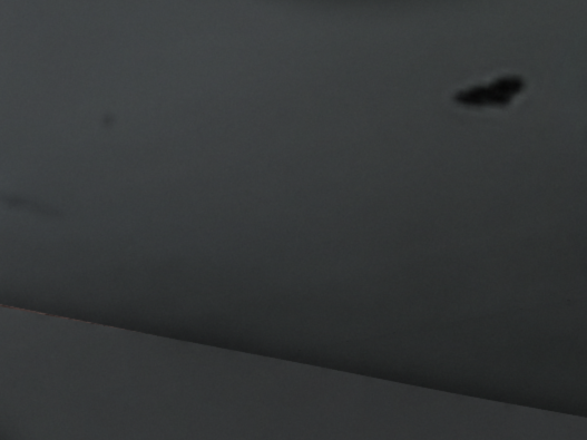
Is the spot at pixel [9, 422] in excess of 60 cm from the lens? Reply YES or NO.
YES
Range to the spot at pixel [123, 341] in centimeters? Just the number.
91
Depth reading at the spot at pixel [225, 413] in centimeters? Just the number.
90
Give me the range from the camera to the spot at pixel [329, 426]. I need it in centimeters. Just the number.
90
